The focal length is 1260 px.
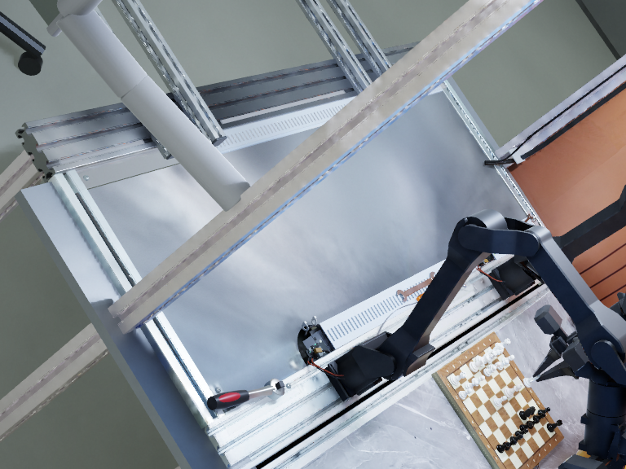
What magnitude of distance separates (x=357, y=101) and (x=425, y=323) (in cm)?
52.5

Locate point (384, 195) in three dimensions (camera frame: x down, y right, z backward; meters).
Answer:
(-0.075, 0.138, -2.431)

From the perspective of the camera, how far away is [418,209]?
8.162 feet

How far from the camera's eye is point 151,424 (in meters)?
2.760

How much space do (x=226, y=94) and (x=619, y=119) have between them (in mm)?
905

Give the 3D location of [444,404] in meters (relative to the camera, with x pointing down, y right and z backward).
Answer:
(0.298, 0.231, -2.197)

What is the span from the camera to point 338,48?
2546 mm

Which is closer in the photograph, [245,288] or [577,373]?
[577,373]

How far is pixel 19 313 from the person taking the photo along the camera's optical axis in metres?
2.678

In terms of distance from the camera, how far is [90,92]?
126.20 inches

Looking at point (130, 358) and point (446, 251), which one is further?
point (446, 251)

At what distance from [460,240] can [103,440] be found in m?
1.138

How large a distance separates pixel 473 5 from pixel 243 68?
2378mm

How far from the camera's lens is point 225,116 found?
86.76 inches

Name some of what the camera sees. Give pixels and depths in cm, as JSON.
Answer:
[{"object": "ratchet wrench", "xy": [275, 389], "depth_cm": 190.1}]

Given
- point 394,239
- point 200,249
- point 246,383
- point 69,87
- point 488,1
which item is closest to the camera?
point 488,1

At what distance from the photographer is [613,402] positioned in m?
1.757

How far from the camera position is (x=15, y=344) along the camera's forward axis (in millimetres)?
2630
